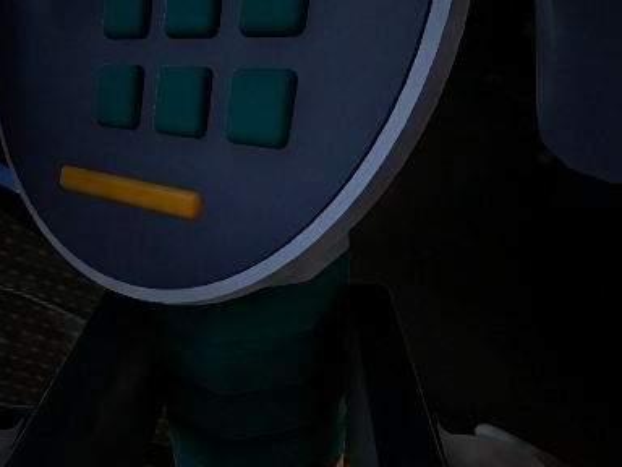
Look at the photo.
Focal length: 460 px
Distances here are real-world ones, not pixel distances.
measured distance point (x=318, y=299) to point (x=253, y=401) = 18 mm
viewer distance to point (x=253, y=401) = 69 mm
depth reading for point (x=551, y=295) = 207 mm
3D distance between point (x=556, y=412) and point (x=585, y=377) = 22 mm
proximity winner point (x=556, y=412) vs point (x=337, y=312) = point (x=337, y=312)
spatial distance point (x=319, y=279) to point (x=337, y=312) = 11 mm
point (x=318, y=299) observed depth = 66 mm
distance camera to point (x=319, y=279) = 66 mm
